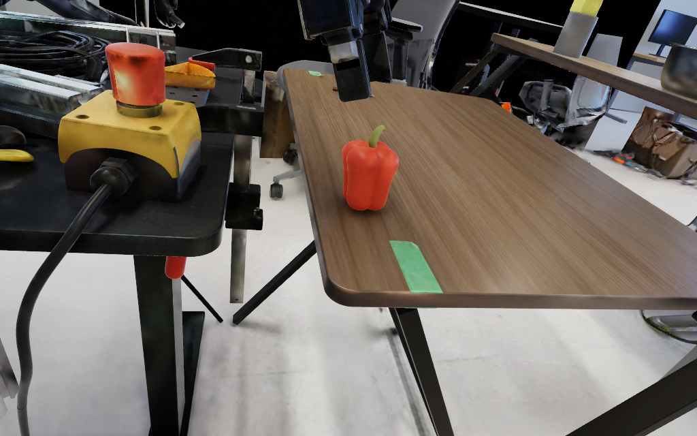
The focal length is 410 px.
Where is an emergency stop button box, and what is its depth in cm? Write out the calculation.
Position in the image: (157, 141)
Edge pixels: (126, 197), (134, 42)
Span in pixels = √((134 - 126)² + (197 - 42)²) = 155 px
Actual span ≈ 11.0 cm
Distance = focal length × actual span / span in pixels = 410 × 11.0 / 155 = 29.1 cm
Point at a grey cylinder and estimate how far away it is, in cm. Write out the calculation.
Position in the image: (569, 44)
Edge pixels: (562, 28), (588, 40)
Span in pixels = √((588 - 562)² + (40 - 28)²) = 29 px
Actual span ≈ 4.3 cm
Distance = focal length × actual span / span in pixels = 410 × 4.3 / 29 = 60.8 cm
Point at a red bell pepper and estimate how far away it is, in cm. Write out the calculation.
Position in the image: (371, 165)
Edge pixels: (369, 138), (372, 209)
Span in pixels = √((372 - 369)² + (209 - 138)²) = 71 px
Actual span ≈ 6.2 cm
Distance = focal length × actual span / span in pixels = 410 × 6.2 / 71 = 35.8 cm
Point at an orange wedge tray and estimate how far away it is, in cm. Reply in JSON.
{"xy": [176, 78], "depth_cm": 51.2}
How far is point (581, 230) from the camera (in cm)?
42.3
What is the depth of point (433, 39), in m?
1.484
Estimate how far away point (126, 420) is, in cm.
86.2
